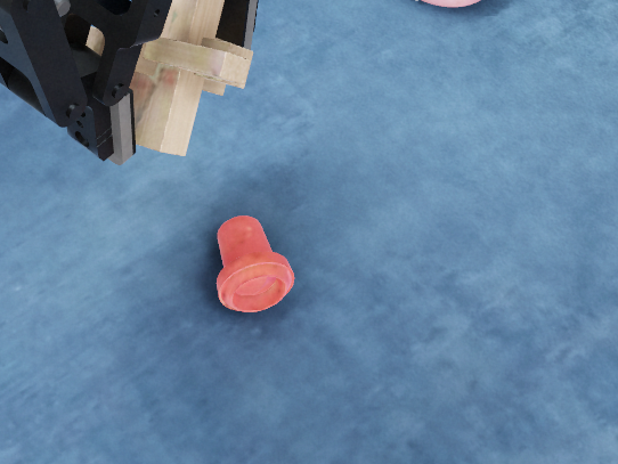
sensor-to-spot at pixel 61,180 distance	14.1 in
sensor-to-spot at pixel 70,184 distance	14.1 in
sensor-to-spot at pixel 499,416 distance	13.1 in
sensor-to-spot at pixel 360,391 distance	13.0 in
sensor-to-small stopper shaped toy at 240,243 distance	13.0 in
